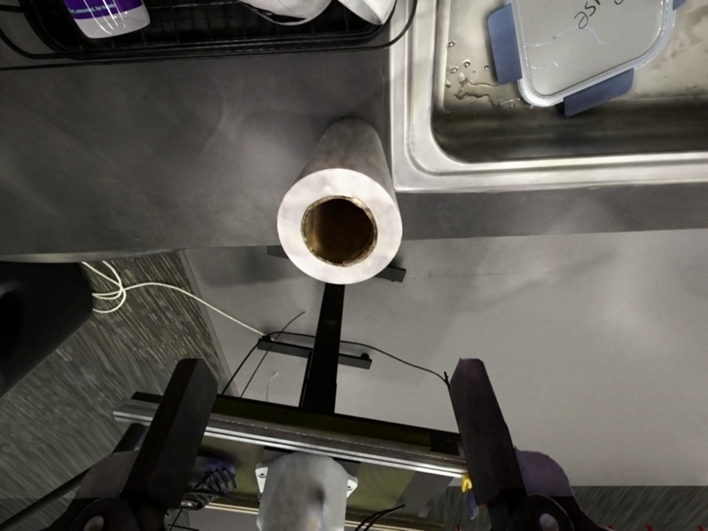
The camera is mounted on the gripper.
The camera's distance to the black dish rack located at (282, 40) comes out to 9 in.
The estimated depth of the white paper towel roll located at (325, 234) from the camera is 8 in.
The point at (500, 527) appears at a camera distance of 3 in.
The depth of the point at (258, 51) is 10 in.
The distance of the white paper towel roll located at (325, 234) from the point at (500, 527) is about 6 in.
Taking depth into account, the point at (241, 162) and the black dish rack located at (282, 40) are 6 in apart.
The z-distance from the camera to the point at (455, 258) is 55 in.
